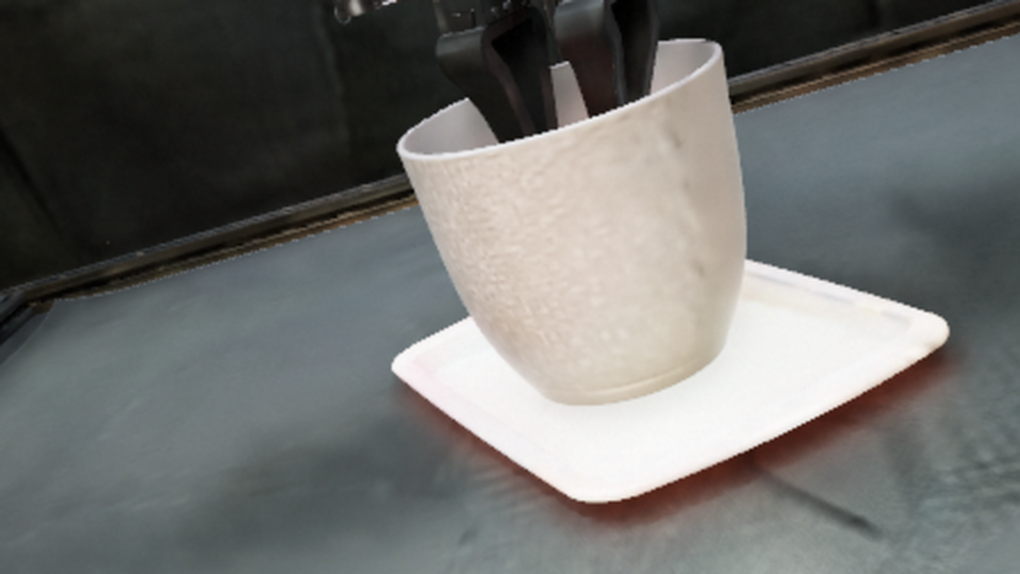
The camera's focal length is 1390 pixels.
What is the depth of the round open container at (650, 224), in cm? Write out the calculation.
Real size ~ 11.0 cm
Edge pixels: (455, 284), (741, 179)
Size in the image = sqrt((741 - 455)**2 + (284 - 179)**2) = 305 px
Depth = focal length * real size / size in the image = 1390 * 11.0 / 305 = 50.1 cm
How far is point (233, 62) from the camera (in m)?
0.936
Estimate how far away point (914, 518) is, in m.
0.393
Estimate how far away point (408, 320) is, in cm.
70.7
